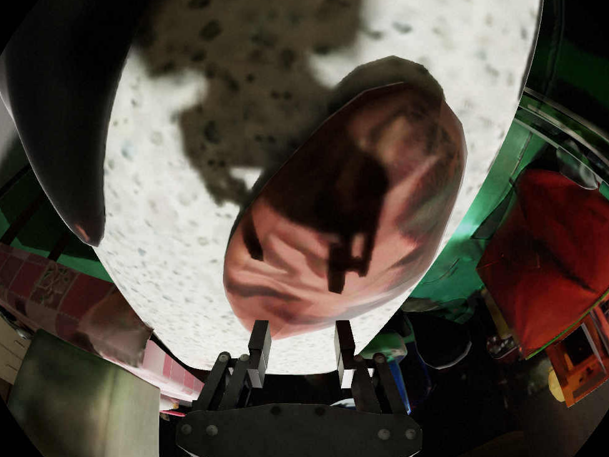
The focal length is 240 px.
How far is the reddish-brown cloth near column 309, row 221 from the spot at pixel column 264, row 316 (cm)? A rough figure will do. About 11 cm
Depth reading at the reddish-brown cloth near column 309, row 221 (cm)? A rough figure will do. About 11 cm
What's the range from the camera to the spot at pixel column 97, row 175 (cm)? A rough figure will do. About 10 cm
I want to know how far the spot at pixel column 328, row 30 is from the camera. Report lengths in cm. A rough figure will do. About 8 cm
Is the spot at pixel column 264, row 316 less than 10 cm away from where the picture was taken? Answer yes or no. No
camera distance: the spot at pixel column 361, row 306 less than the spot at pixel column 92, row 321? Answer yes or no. Yes
